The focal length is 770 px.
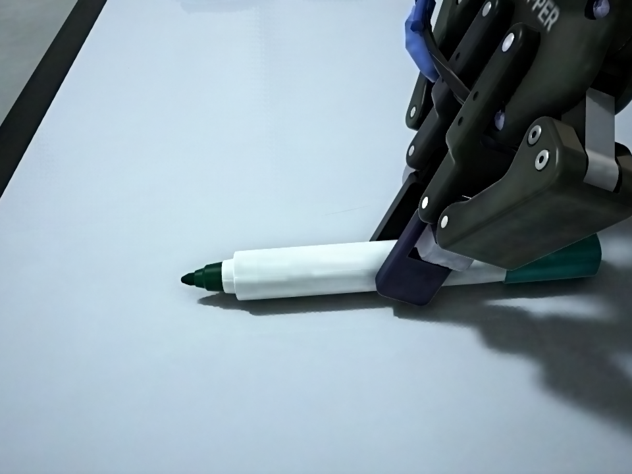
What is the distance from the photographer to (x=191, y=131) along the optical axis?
1.291 feet

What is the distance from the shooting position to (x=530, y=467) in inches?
9.00

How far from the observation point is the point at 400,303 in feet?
0.94

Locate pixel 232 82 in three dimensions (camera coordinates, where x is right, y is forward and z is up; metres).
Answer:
(-0.047, 0.433, 0.087)

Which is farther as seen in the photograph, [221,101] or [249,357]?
[221,101]

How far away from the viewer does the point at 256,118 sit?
40.0 centimetres

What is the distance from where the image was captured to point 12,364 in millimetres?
275

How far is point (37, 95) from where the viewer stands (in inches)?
17.15

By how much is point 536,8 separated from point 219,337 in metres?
0.15

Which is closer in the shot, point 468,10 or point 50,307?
point 468,10

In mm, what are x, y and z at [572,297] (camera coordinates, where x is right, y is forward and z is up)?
(94, 282, -22)

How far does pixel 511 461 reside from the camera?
23.1 centimetres

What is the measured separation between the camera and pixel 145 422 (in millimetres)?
251

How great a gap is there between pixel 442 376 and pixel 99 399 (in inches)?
4.59

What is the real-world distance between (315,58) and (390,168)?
0.406 feet

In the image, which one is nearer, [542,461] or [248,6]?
[542,461]

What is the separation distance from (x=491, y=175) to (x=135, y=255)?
0.15m
